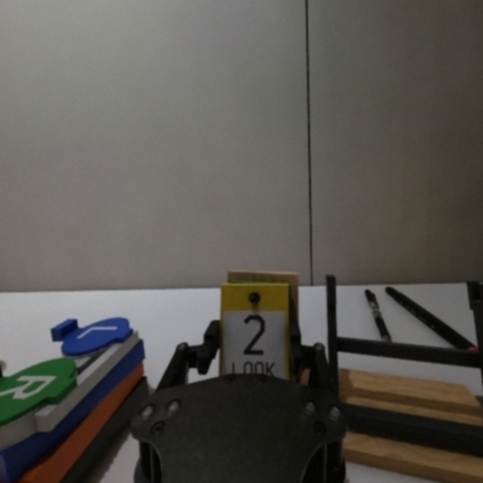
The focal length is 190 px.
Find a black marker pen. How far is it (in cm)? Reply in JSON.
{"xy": [433, 323], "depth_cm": 25.6}
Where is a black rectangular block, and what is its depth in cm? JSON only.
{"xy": [120, 419], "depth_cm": 15.9}
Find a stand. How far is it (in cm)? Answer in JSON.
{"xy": [397, 439], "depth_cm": 13.8}
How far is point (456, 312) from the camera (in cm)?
29.9
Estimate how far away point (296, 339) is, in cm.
13.5
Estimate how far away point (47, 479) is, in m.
0.11
